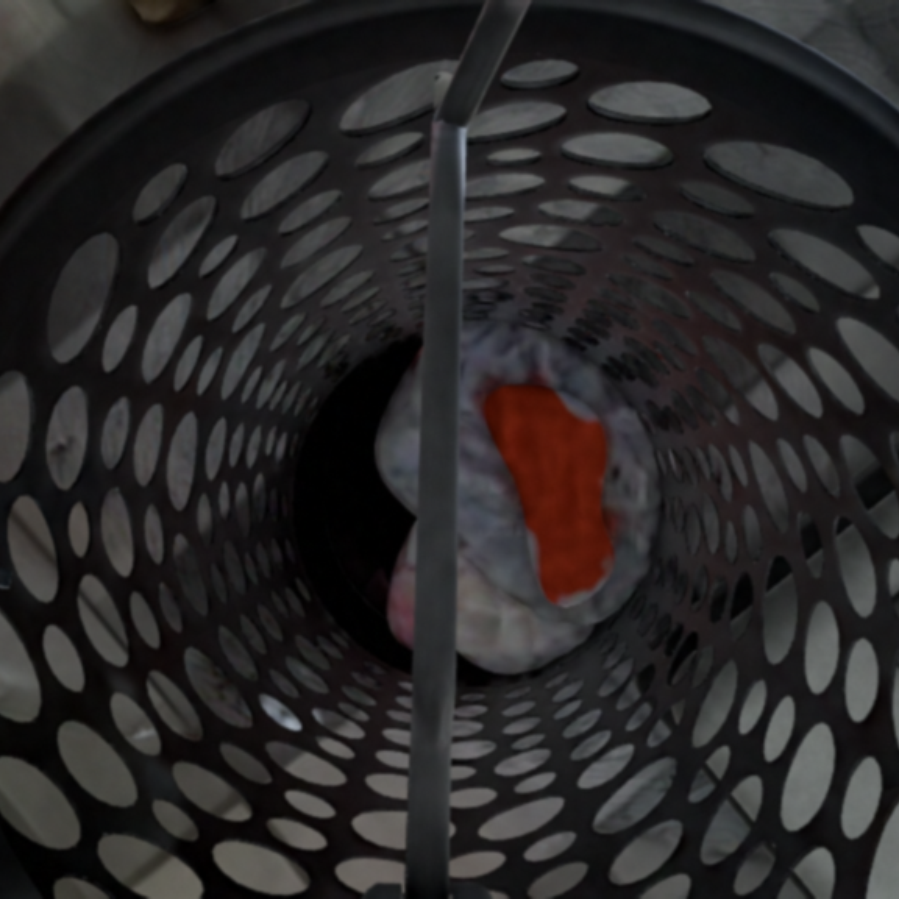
Describe the move, relative to the hand, that would put the fingertips at the black laundry basket at pixel [186, 110].
left 3.3 inches; up 2.9 inches; forward 11.9 inches
